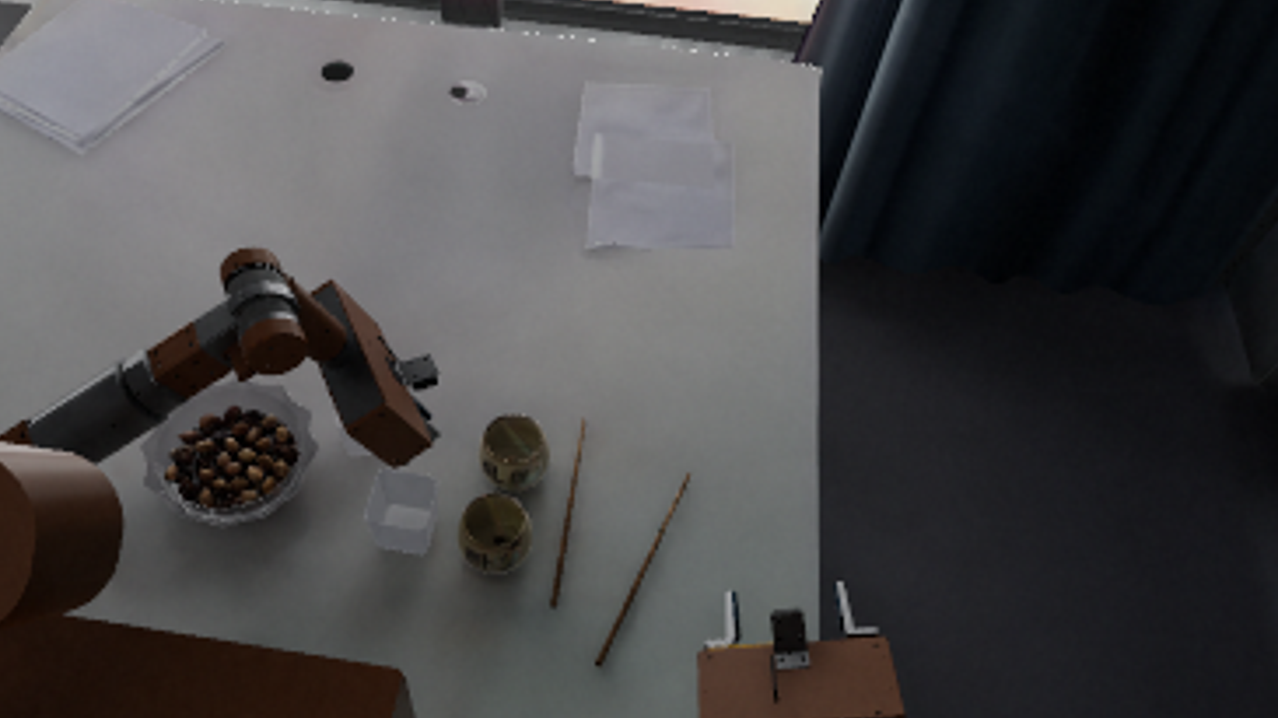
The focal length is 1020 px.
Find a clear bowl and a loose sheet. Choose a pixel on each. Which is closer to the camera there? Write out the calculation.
Clear bowl: pixel (229, 397), depth: about 113.1 cm
Loose sheet: pixel (674, 218), depth: about 135.6 cm
Compare the depths: 113.1 < 135.6
Closer: clear bowl
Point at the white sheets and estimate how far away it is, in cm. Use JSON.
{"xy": [61, 89], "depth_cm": 146.7}
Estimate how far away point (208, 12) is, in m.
1.584
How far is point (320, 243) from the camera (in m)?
1.317
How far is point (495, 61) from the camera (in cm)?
153.3
